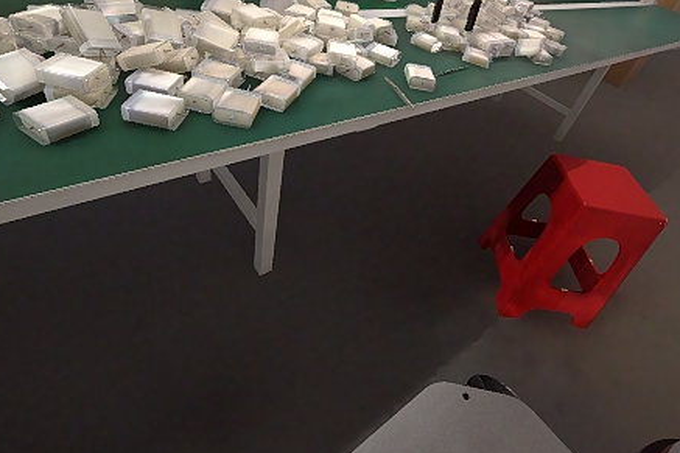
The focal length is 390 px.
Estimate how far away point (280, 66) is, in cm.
49.8
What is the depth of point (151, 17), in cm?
46.8
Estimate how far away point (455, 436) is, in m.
0.647
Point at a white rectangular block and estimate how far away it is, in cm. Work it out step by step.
Pixel: (338, 50)
Edges: (327, 51), (356, 56)
Size in pixels = √((356 - 327)² + (56 - 51)²) = 29 px
Physical size ≈ 4.2 cm
Depth = focal length × physical size / size in pixels = 390 × 4.2 / 29 = 56.5 cm
